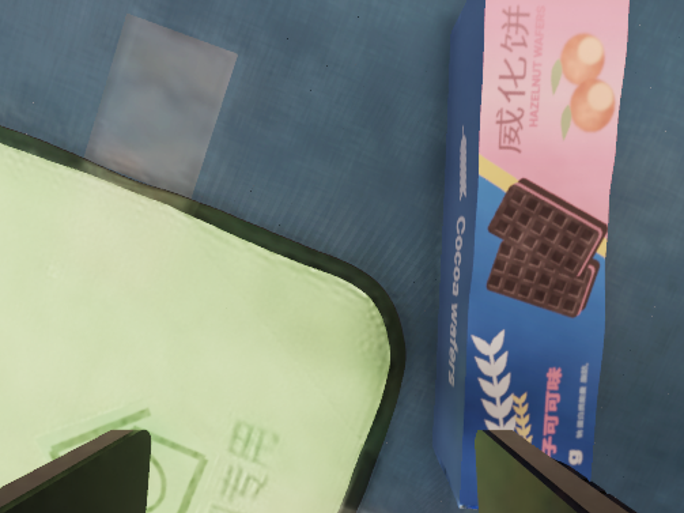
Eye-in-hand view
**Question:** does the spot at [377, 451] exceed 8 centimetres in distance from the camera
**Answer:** yep

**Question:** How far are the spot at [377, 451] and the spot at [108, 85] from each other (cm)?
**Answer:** roughly 22.4 centimetres

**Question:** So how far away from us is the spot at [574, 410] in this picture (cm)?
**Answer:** roughly 13.3 centimetres

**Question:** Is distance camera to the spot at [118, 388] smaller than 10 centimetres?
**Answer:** nope

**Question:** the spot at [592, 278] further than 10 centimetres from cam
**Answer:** yep

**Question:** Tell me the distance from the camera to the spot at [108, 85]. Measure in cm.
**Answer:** roughly 16.2 centimetres

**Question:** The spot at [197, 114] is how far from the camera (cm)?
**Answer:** roughly 16.4 centimetres

